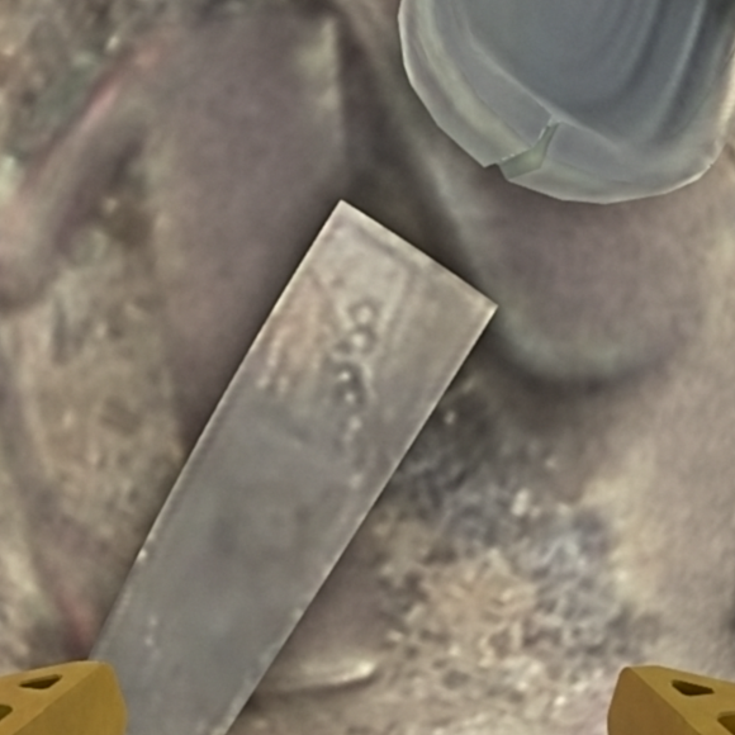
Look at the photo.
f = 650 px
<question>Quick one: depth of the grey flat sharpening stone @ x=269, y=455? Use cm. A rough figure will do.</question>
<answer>About 16 cm.</answer>
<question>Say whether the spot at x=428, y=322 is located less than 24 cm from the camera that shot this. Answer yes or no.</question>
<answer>Yes.</answer>
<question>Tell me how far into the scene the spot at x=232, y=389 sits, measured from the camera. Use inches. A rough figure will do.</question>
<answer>About 6 in.</answer>
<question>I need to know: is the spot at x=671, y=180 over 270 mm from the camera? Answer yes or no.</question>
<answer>No.</answer>
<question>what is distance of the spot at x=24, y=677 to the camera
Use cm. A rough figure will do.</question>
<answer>About 8 cm.</answer>
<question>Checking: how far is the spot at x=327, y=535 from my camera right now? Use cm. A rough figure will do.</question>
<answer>About 17 cm.</answer>
